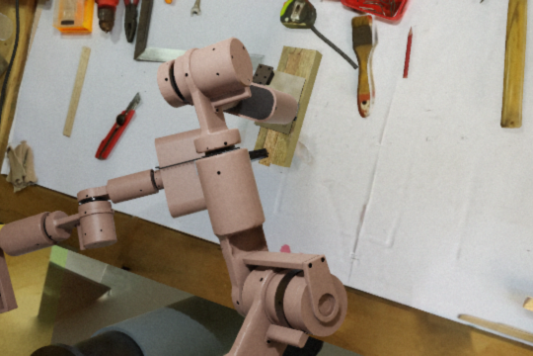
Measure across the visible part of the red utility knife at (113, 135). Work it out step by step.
True span ≈ 17.4 cm
Edges: (98, 159), (140, 93)
Apparent span = √((140 − 98)² + (159 − 93)²) = 78 px
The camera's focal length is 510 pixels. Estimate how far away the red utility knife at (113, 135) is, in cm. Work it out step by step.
Distance = focal length × true span ÷ apparent span = 510 × 17.4 ÷ 78 = 113.8 cm
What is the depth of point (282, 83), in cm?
92.7
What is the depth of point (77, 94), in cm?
118.5
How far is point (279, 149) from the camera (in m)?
0.94
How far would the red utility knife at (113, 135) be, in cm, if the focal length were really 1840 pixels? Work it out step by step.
Distance = focal length × true span ÷ apparent span = 1840 × 17.4 ÷ 78 = 410.5 cm
